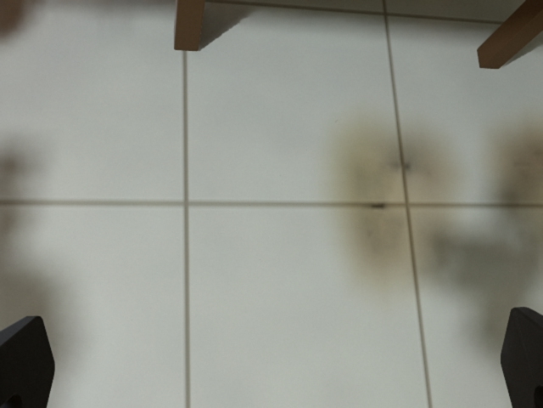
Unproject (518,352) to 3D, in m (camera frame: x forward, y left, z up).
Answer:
(0.108, -0.046, -0.027)

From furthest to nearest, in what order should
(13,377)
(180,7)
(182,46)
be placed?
(182,46) > (180,7) > (13,377)

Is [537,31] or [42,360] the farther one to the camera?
[537,31]

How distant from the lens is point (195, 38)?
3.046 feet

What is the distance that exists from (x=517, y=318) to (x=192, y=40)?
0.89 meters

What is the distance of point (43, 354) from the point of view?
4.43 inches

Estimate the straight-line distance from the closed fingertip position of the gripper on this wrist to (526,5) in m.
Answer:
0.98

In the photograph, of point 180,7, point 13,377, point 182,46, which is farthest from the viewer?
point 182,46

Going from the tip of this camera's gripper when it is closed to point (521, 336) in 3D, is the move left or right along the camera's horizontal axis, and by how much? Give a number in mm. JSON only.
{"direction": "right", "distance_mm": 45}

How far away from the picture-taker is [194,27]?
35.38 inches

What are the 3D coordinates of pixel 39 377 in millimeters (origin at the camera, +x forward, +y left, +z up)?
(111, 44, -33)

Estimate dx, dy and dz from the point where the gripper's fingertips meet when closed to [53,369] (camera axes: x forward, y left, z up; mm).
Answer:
(2, 45, -7)

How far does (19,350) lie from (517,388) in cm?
9.0

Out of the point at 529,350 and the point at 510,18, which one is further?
the point at 510,18

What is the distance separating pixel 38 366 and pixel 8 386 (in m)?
0.01

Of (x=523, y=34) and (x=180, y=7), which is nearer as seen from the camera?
(x=180, y=7)

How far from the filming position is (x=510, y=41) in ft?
3.22

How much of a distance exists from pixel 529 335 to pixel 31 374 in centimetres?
9.0

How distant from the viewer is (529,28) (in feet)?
3.10

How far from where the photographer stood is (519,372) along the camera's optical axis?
0.354 feet

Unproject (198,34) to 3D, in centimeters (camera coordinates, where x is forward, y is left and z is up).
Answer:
(91.7, 11.4, 26.5)

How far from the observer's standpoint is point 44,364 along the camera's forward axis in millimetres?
113

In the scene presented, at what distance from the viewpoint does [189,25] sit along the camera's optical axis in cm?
89.1

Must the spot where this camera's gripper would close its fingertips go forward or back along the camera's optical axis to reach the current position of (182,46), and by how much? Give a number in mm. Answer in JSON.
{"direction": "forward", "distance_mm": 833}

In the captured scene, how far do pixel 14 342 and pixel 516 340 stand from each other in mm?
90

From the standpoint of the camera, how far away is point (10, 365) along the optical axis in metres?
0.10
